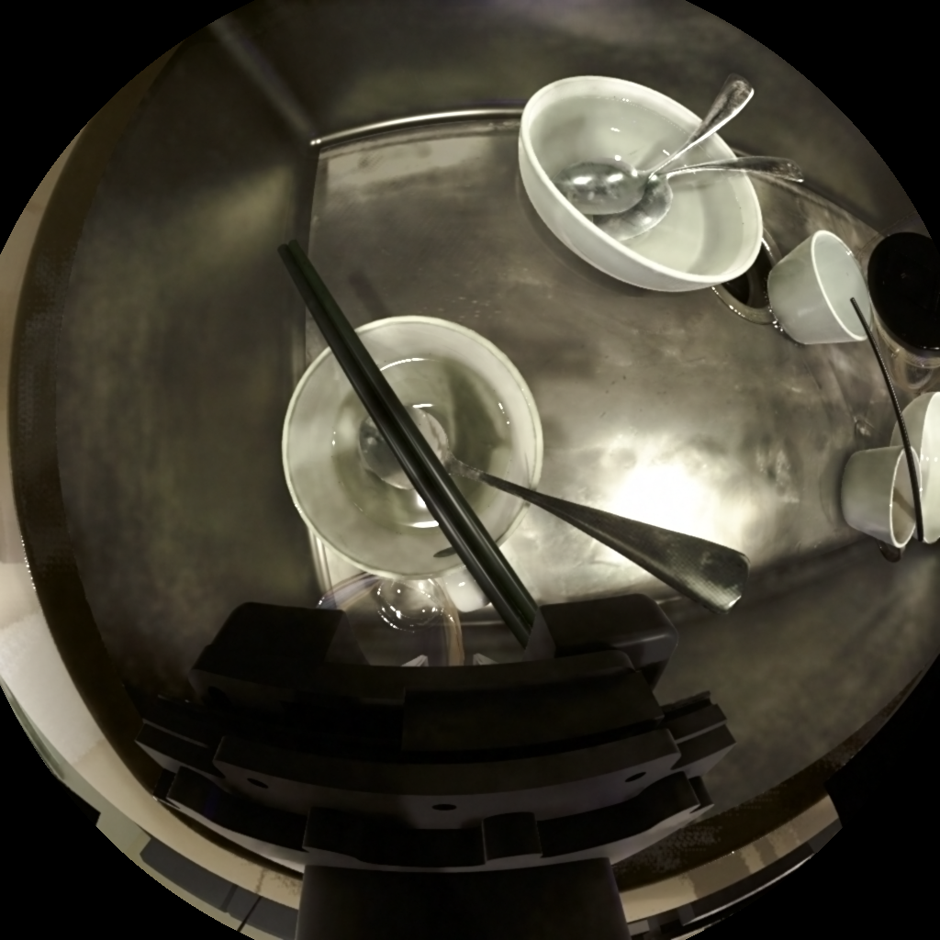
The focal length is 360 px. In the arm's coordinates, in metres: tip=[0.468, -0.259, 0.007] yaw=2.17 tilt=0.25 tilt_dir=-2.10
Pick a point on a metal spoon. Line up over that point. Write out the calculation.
Metal spoon: pixel (731, 162)
Spot straight below the gripper: (455, 632)
Error right in the picture ≈ 0.185 m
Error up in the picture ≈ 0.290 m
Picture right, in the arm's axes = (cos(yaw), sin(yaw)) = (cos(2.17), sin(2.17)) = (-0.564, 0.826)
Picture up, in the arm's axes = (-sin(yaw), cos(yaw)) = (-0.826, -0.564)
Move = error right × picture right + error up × picture up = 0.185 × (-0.564, 0.826) + 0.290 × (-0.826, -0.564) = (-0.344, -0.011) m
New position = tip + move = (0.468, -0.259) + (-0.344, -0.011) = (0.124, -0.270) m
Length of the move = √((-0.344)² + (-0.011)²) = 0.344 m
Lined up to begin with (within 0.02 m)? 0.344 ≥ 0.02, so no
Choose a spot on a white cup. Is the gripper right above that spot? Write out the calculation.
White cup: pixel (867, 485)
Spot straight below the gripper: (455, 632)
Error right in the picture ≈ 0.346 m
Error up in the picture ≈ 0.068 m
Picture right, in the arm's axes = (cos(yaw), sin(yaw)) = (cos(2.17), sin(2.17)) = (-0.564, 0.826)
Picture up, in the arm's axes = (-sin(yaw), cos(yaw)) = (-0.826, -0.564)
Move = error right × picture right + error up × picture up = 0.346 × (-0.564, 0.826) + 0.068 × (-0.826, -0.564) = (-0.251, 0.247) m
New position = tip + move = (0.468, -0.259) + (-0.251, 0.247) = (0.217, -0.012) m
Length of the move = √((-0.251)² + 0.247²) = 0.352 m
Lined up (within 0.02 m)? 0.352 ≥ 0.02, so no
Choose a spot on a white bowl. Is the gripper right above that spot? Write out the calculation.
White bowl: pixel (610, 199)
Spot straight below the gripper: (455, 632)
Error right in the picture ≈ 0.089 m
Error up in the picture ≈ 0.235 m
Picture right, in the arm's axes = (cos(yaw), sin(yaw)) = (cos(2.17), sin(2.17)) = (-0.564, 0.826)
Picture up, in the arm's axes = (-sin(yaw), cos(yaw)) = (-0.826, -0.564)
Move = error right × picture right + error up × picture up = 0.089 × (-0.564, 0.826) + 0.235 × (-0.826, -0.564) = (-0.244, -0.059) m
New position = tip + move = (0.468, -0.259) + (-0.244, -0.059) = (0.224, -0.318) m
Length of the move = √((-0.244)² + (-0.059)²) = 0.251 m
Lined up (within 0.02 m)? 0.251 ≥ 0.02, so no
